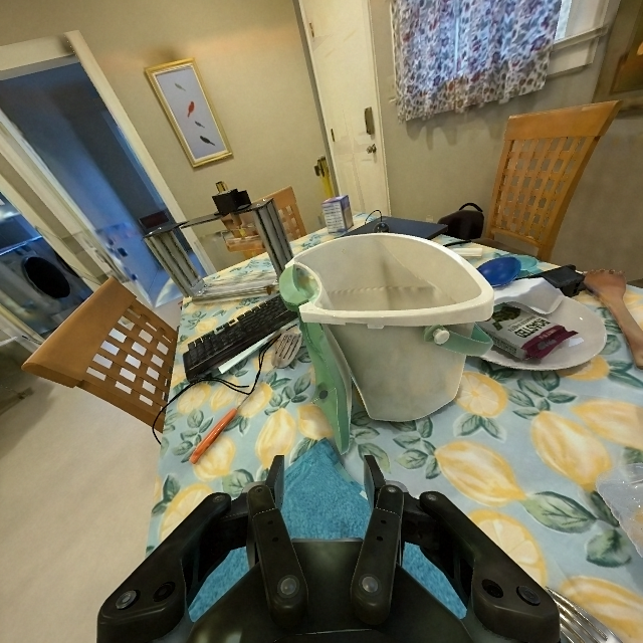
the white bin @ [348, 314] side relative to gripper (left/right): right
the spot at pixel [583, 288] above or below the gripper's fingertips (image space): above
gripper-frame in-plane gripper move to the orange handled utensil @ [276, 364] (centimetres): 10 left, 2 up
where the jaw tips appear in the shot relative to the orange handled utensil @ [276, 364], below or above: below
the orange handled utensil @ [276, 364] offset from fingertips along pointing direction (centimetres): 38
